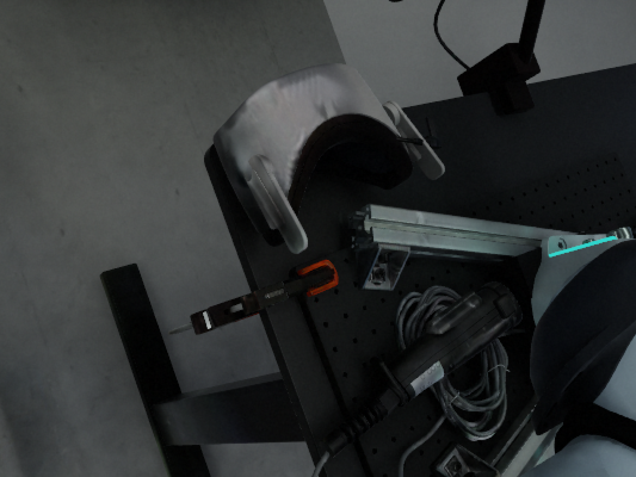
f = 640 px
closest between the spot at pixel x=73, y=326 and the spot at pixel x=585, y=283: spot at pixel x=585, y=283
the grey cable at x=499, y=355 camera range (inches): 27
the black cylinder at x=496, y=315 depth estimate (inches): 26
depth of the spot at pixel x=113, y=384 (inches): 46
3D dist the black cylinder at x=496, y=315 to the grey cable at x=499, y=355 (inches): 2
shallower of the spot at pixel x=270, y=247 and the spot at pixel x=16, y=260: spot at pixel x=270, y=247
the spot at pixel x=283, y=361 or the spot at pixel x=149, y=403 farther away: spot at pixel x=149, y=403
